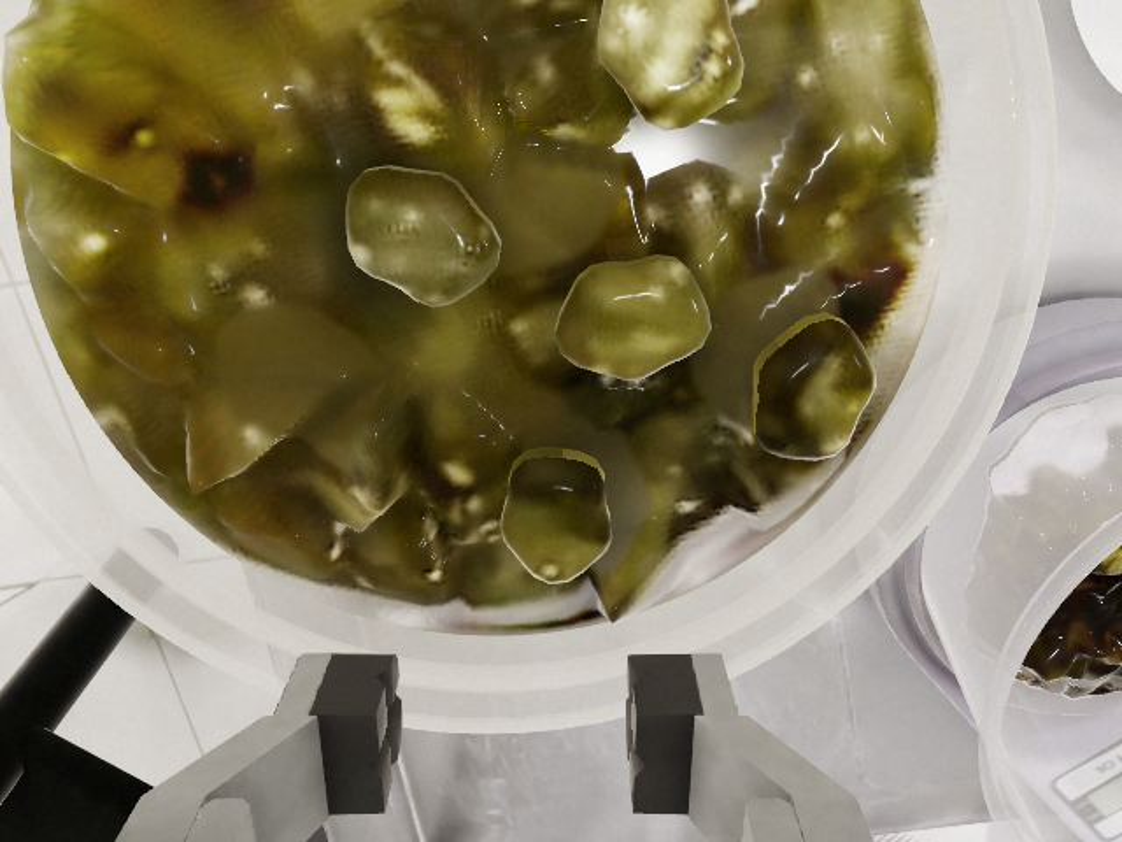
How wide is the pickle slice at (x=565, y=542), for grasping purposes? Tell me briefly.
The pickle slice at (x=565, y=542) is approximately 2.2 centimetres in width.
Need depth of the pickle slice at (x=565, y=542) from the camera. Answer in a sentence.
The photo places the pickle slice at (x=565, y=542) at a depth of 19.2 centimetres.
